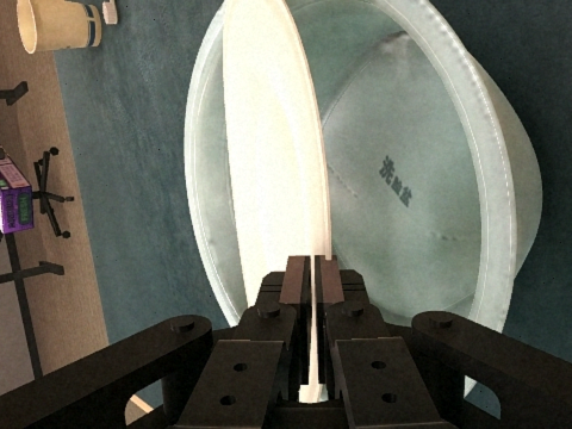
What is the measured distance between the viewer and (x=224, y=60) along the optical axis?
11.62 inches

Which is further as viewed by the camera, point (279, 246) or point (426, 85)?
point (426, 85)

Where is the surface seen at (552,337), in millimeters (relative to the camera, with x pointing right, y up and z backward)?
(145, -67, -277)

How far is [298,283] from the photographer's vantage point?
0.134 metres

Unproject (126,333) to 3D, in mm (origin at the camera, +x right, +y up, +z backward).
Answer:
(-255, -190, -842)

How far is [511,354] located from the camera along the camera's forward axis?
95 millimetres

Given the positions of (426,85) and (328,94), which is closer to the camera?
(426,85)

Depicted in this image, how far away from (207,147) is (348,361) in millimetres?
297

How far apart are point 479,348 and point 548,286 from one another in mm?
205

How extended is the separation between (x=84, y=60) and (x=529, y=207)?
27.92 inches

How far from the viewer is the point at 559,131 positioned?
0.255 metres

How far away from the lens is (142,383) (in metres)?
0.097

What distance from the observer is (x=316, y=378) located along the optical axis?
16.9 cm

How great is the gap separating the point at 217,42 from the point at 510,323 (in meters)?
0.241

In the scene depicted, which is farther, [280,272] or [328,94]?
[328,94]

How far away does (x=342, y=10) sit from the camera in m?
0.290

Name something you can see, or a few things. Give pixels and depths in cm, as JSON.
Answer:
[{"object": "purple toothpaste box", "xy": [1, 199], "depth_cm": 62.0}, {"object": "white paper cup", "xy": [69, 32], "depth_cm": 67.0}]

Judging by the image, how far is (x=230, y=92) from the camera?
297 mm
